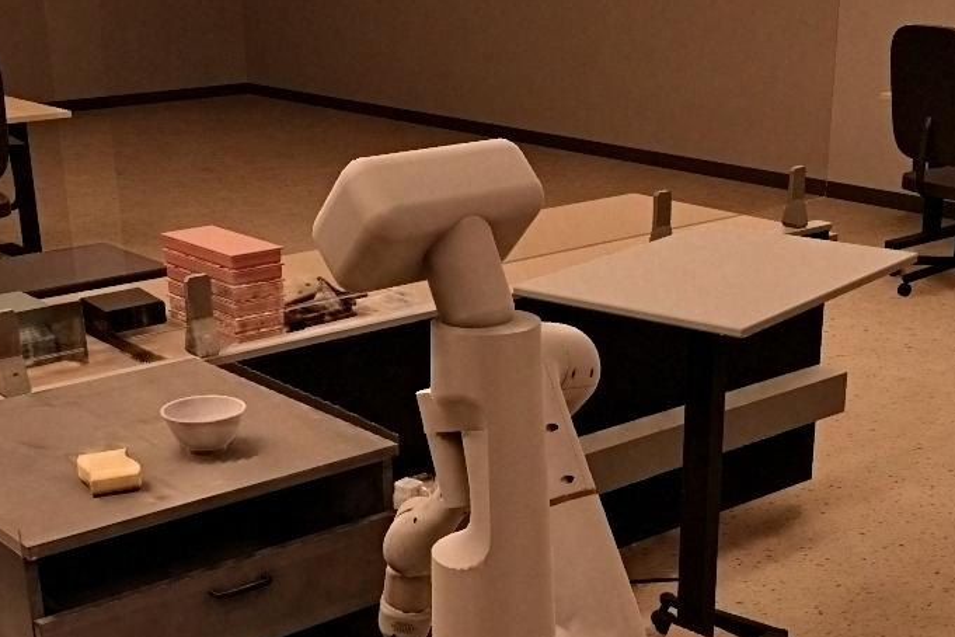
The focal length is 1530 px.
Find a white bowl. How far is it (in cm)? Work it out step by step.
Pixel: (209, 437)
Opposite edges: (167, 425), (239, 425)
Span in pixels = 239 − 167 = 72 px
True span ≈ 10.8 cm
Distance from the camera = focal length × true span ÷ span in pixels = 1530 × 10.8 ÷ 72 = 229.5 cm
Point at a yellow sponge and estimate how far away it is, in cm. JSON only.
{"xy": [108, 477], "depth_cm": 219.2}
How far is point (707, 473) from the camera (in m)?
3.078
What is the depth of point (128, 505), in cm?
216.7
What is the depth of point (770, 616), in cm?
375.1
